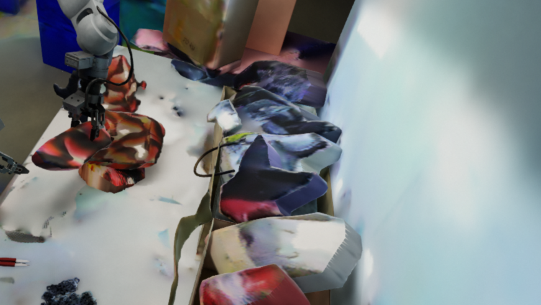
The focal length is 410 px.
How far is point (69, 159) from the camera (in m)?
1.070
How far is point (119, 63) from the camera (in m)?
1.642
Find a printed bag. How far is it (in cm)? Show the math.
Pixel: (73, 144)
Endpoints: (40, 167), (106, 130)
Span in pixels = √((106 - 40)² + (167 - 130)²) = 76 px
True span ≈ 21.3 cm
Distance from the camera = focal length × true span / span in pixels = 410 × 21.3 / 76 = 114.9 cm
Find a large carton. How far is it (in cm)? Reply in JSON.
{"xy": [205, 22], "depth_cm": 167.1}
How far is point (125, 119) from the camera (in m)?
1.372
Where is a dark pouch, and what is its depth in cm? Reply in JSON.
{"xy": [264, 193], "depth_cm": 105.4}
